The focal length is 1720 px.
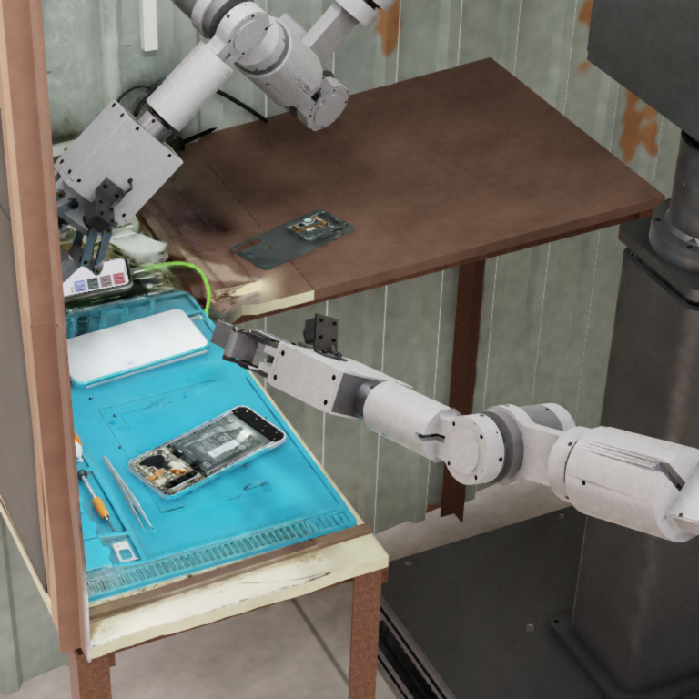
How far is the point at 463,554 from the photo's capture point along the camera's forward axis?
7.670ft

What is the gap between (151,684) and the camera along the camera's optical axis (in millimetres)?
2704

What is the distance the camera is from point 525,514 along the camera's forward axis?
3.076 m

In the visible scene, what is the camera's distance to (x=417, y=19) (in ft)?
8.162

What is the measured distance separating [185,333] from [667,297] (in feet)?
1.750

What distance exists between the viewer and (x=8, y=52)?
1.214 metres

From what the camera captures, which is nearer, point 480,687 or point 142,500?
point 142,500

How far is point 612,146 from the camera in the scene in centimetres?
286.8

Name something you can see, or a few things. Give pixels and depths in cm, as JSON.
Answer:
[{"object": "opened phone", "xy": [241, 428], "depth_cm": 179.0}, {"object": "dark phone back cover", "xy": [260, 257], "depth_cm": 208.9}, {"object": "silver tweezers", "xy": [118, 481], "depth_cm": 170.9}, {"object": "phone board cover", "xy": [309, 230], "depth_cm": 213.6}]

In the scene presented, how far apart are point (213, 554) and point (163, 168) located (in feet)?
1.355

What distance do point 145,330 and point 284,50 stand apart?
348mm

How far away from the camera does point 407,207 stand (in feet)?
7.236

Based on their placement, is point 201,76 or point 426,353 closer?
point 201,76

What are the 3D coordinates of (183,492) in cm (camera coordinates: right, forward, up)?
(-16.5, 170.3, -14.2)

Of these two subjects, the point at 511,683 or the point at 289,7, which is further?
the point at 289,7

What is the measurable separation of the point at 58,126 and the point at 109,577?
0.806 meters

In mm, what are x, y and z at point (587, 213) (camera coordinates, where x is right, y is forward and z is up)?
(306, 2206, 175)

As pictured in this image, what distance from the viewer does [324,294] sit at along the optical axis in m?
2.047
